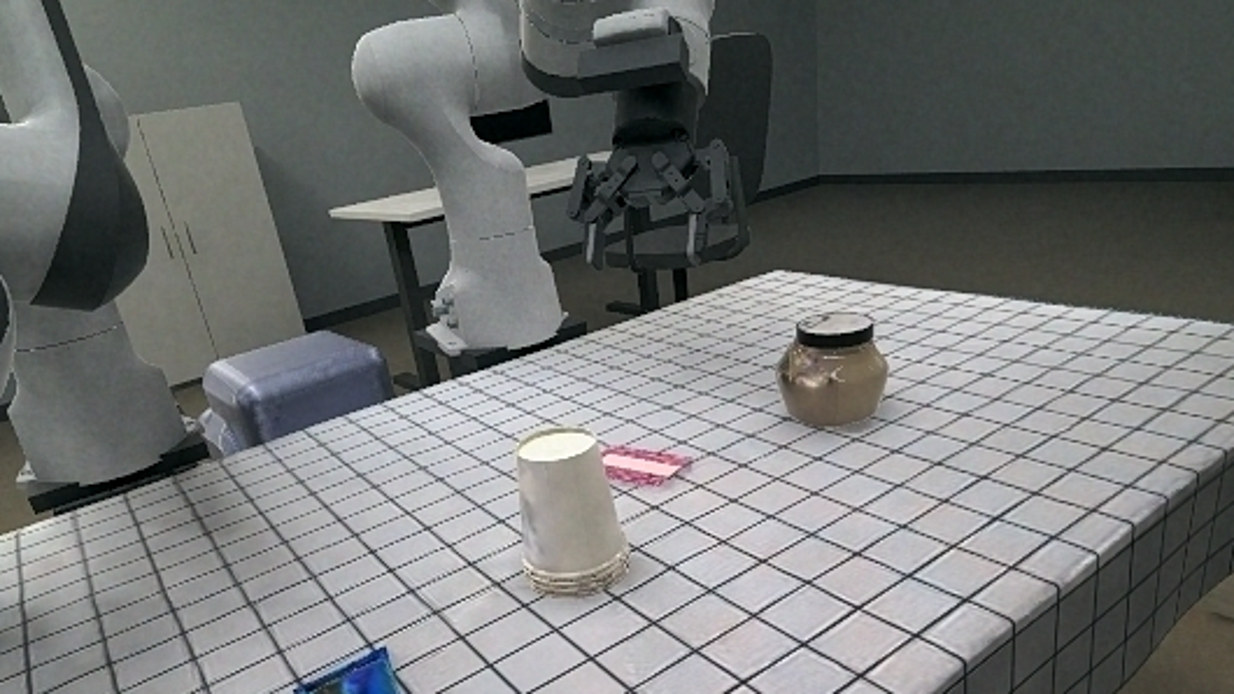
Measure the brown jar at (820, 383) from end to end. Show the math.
Actual span ~ 8.8 cm
Edge pixels: (777, 382), (884, 385)
Apparent span = sqrt((884 - 777)**2 + (385 - 382)**2) = 107 px
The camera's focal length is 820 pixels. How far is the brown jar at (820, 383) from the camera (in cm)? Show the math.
Depth = focal length * actual span / apparent span = 820 * 8.8 / 107 = 67.4 cm
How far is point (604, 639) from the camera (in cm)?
48.9
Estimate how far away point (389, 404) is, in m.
0.952
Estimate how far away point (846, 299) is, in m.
1.075
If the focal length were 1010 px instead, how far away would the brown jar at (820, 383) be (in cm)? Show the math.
Depth = focal length * actual span / apparent span = 1010 * 8.8 / 107 = 83.1 cm
